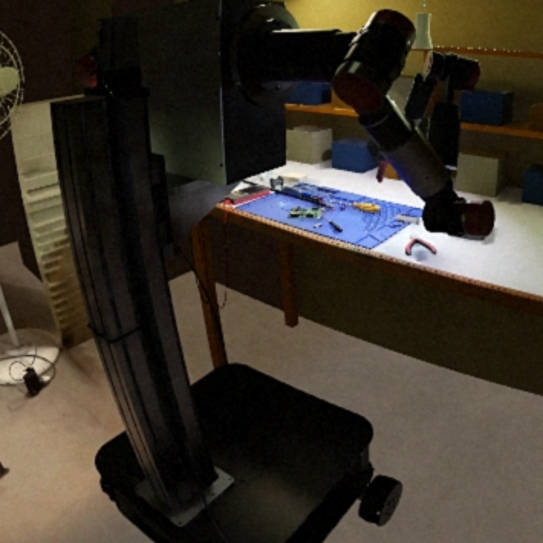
- Tell me how far into the scene the spot at (341, 221) sits, measured from the camera. Use mm. Digits only.
= 1183
- I'm trying to figure out how much farther back the blue silicone work mat located at (273, 207) is than the spot at (396, 262). Any idea, in mm? Digits only.
= 346
- How far off is the spot at (175, 199) from whoever took this picture, in mm? Digits only.
= 798
- So how far away from us is the spot at (175, 187) in this picture, in mm? Digits only.
= 776
- Please report the distance between the lens and the spot at (127, 422). Use mm. Digits only.
= 935
- depth from camera for the spot at (202, 419)
Use mm. Digits only.
= 1311
- The spot at (266, 465) closer than 2700 mm to the lens?
= yes
